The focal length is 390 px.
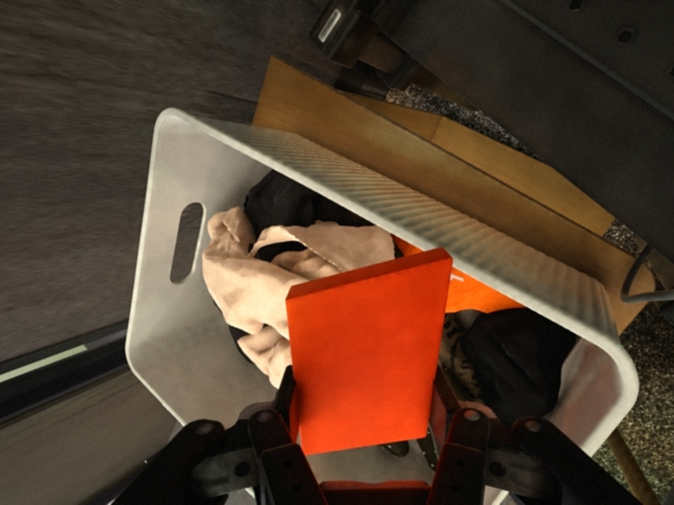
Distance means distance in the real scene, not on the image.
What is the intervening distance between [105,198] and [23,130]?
16.8cm

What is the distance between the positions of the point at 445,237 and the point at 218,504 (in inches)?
7.64

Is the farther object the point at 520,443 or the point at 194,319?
the point at 194,319

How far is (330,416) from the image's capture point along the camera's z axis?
167 mm

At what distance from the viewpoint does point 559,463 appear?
110 millimetres

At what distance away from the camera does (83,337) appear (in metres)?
0.905

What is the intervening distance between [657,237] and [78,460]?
6.098ft

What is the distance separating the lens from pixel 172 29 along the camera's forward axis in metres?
0.531

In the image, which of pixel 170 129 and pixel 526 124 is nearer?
pixel 526 124

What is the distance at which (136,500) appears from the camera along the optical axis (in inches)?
4.00

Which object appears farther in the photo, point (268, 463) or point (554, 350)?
point (554, 350)

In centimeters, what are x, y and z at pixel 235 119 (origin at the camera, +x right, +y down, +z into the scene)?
(-18.5, -24.4, 72.8)

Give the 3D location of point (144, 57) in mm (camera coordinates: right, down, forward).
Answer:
(-255, -260, 531)

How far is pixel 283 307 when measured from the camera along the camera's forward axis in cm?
31.2

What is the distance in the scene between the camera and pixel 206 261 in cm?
37.0

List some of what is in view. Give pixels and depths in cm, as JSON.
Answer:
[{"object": "orange block", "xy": [383, 397], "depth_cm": 16.3}]

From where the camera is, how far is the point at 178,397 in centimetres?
41.7

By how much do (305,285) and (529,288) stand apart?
137 millimetres
